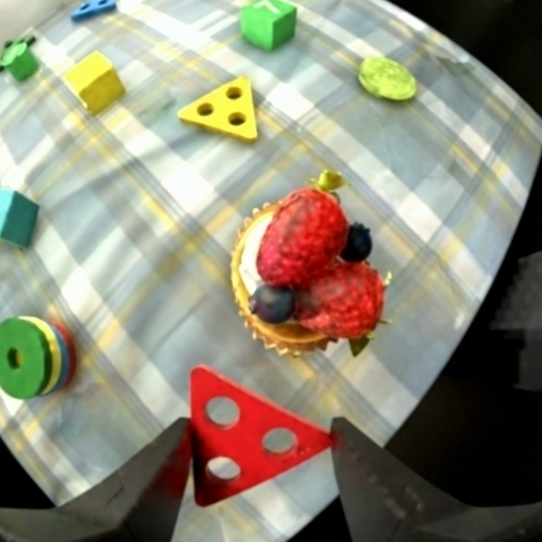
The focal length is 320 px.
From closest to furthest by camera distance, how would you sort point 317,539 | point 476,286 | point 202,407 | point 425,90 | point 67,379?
point 202,407 → point 67,379 → point 476,286 → point 425,90 → point 317,539

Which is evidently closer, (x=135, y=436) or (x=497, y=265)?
(x=135, y=436)

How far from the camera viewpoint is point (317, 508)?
0.469 feet

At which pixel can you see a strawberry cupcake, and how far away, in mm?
(307, 241), 93 mm

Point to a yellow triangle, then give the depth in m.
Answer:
(221,95), 0.179 m

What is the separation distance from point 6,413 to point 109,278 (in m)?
0.126

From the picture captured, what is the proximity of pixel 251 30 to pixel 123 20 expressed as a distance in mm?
137

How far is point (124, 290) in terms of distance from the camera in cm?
16.3

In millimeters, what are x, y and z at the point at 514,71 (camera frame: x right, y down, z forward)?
(491, -393, 408)

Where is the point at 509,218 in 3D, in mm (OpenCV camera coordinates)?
(171, -36, 180)

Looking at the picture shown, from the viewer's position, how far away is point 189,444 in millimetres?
90

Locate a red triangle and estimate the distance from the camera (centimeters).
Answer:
(204, 386), 9.7 centimeters

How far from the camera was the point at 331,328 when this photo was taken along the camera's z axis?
0.327ft

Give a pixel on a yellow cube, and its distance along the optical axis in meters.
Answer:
[88, 76], 0.156 meters

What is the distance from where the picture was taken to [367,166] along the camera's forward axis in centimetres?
18.1

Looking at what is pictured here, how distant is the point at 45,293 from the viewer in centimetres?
16.0

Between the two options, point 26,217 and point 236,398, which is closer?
point 236,398

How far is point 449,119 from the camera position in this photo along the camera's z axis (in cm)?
19.2

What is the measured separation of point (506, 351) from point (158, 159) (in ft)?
1.480

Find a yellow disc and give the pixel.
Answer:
(56, 355)

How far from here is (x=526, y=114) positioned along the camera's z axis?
202 millimetres

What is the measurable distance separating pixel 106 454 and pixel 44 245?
0.135 meters

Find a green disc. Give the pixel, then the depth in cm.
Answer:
(6, 373), 11.9 cm
